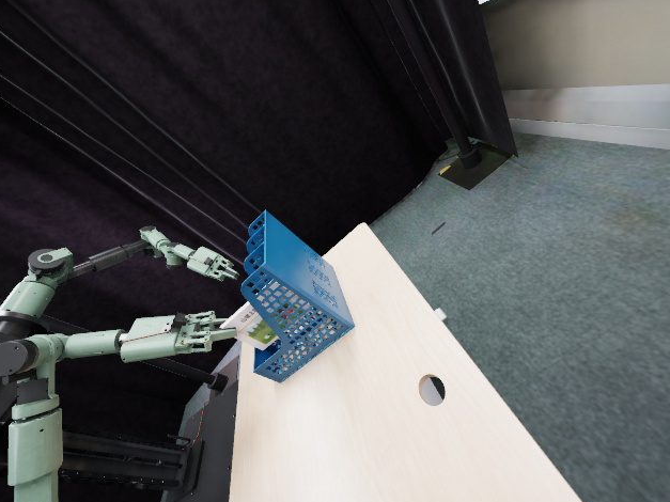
Question: Estimate depth: the point at 483,118.
Answer: approximately 1.33 m

Question: Along the viewing direction, how far away is the point at 596,427?
Answer: approximately 0.70 m

Question: what is distance of the point at 67,408 to the camera
Answer: approximately 1.64 m

Question: depth of the point at 297,229
Answer: approximately 1.87 m

Question: Tell me which of the point at 404,58 and the point at 42,458 is more distant from the lens.
Answer: the point at 404,58

